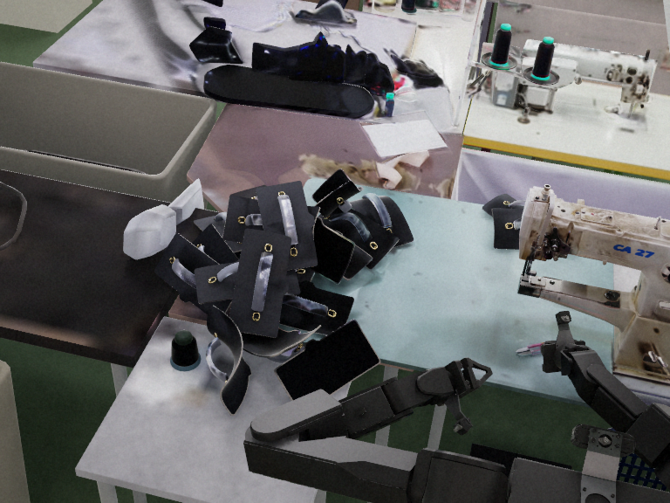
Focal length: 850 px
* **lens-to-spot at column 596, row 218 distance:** 1.92 m.
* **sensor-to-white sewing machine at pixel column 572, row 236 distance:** 1.94 m.
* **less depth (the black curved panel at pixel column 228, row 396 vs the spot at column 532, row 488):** The spot at column 532, row 488.
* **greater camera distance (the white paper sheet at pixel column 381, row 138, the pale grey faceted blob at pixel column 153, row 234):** The white paper sheet.
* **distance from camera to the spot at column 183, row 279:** 2.14 m.
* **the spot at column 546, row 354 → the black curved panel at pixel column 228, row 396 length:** 0.72 m.
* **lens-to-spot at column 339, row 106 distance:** 2.94 m.
